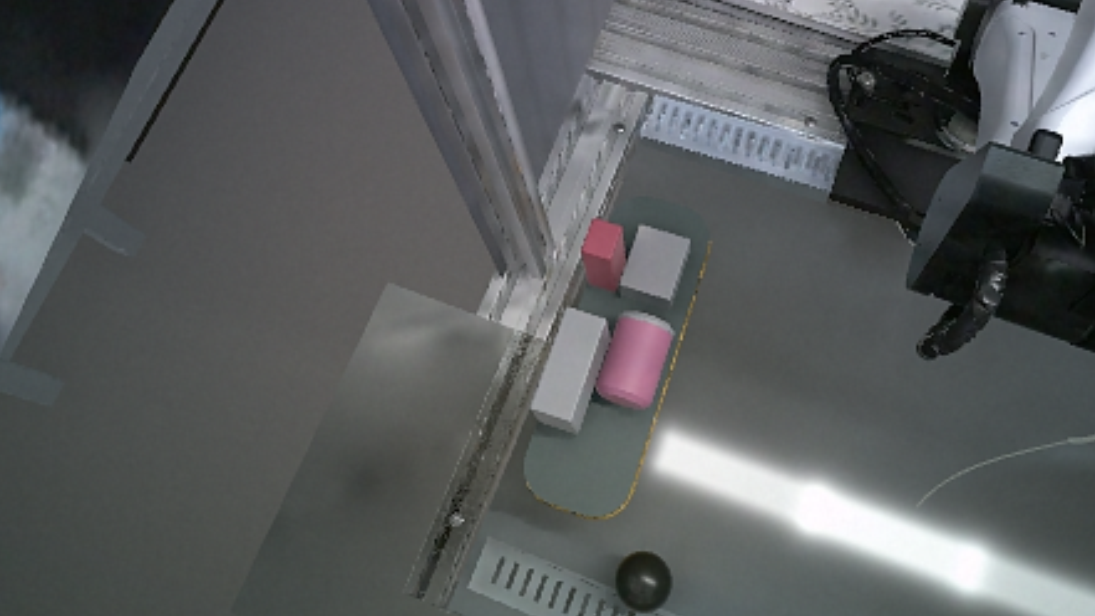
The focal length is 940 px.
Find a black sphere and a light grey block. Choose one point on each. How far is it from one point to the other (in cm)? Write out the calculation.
Black sphere: at (636, 579), depth ~ 62.2 cm
Light grey block: at (579, 353), depth ~ 59.8 cm
Offset in the image plane ~ 15.7 cm
Depth offset = 62.2 - 59.8 = 2.4 cm
Distance = sqrt(offset in the image plane**2 + depth offset**2) = sqrt(15.7**2 + 2.4**2) = 15.9 cm
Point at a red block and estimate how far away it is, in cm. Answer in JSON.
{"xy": [604, 274], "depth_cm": 63.1}
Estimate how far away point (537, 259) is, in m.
0.701
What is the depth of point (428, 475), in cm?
69.0
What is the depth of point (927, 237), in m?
0.459
